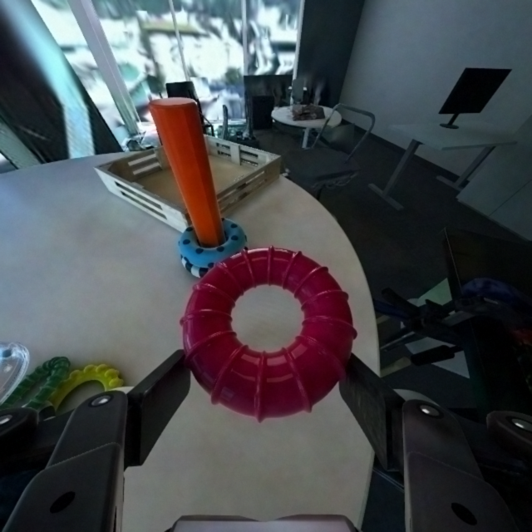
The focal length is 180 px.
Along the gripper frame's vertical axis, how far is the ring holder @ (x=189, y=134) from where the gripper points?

Up: 17.3 centimetres.

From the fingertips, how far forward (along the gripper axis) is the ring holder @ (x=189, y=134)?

Approx. 4.4 centimetres.

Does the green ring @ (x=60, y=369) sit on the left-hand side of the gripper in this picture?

Yep.

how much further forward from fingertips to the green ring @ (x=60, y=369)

Approx. 6.9 centimetres.

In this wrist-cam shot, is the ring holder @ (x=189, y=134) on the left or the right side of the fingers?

Left.

